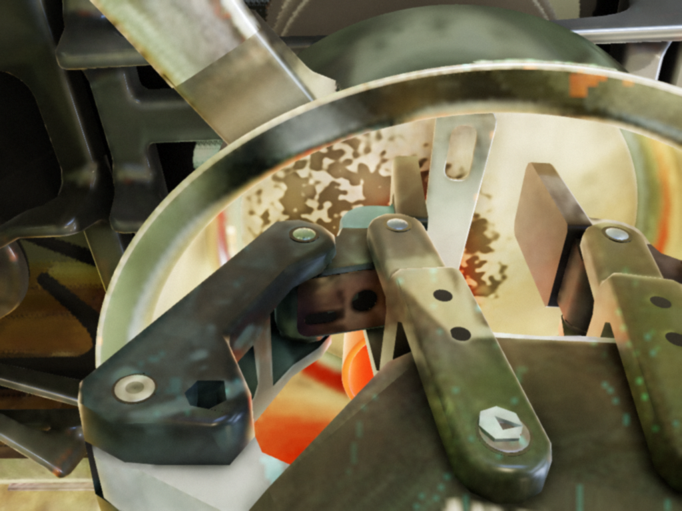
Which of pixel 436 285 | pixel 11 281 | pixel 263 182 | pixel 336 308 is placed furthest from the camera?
pixel 11 281

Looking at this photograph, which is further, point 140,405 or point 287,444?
point 287,444

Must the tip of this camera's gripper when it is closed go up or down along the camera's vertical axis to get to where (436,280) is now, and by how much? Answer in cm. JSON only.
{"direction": "down", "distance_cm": 2.1}

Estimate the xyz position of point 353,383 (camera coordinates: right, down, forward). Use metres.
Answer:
(0.005, 0.047, 0.226)

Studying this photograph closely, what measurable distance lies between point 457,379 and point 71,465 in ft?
1.04

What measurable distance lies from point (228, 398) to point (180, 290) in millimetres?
105

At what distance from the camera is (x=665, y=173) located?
0.20 metres

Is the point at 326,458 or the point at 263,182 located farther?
the point at 263,182

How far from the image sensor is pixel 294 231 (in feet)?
0.39

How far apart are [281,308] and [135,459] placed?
0.05 m

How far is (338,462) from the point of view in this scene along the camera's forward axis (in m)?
0.07

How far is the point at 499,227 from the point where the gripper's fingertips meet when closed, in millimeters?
55

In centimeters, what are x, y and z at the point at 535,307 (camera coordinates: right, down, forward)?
(7.6, 2.0, 23.9)

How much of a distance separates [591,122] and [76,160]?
0.19 metres

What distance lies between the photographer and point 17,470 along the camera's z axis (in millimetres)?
430

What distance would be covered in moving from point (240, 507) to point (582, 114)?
0.08 m

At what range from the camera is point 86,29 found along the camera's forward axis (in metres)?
0.21

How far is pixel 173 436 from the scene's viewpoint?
0.08m

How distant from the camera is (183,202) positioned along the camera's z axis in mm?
119

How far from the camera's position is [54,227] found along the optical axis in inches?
9.29

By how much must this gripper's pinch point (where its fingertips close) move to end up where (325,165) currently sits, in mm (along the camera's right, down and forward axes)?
(-39, -13, 38)

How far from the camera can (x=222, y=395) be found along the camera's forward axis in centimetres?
8.4

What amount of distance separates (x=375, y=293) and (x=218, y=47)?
55 millimetres

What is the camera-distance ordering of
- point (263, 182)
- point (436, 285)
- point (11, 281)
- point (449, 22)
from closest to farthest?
point (436, 285)
point (449, 22)
point (263, 182)
point (11, 281)

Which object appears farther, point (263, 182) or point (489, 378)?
point (263, 182)

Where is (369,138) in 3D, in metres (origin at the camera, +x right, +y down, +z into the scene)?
(0.009, -0.038, 0.200)

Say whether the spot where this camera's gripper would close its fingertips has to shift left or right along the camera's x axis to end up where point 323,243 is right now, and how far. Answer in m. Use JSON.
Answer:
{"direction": "left", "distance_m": 0.037}
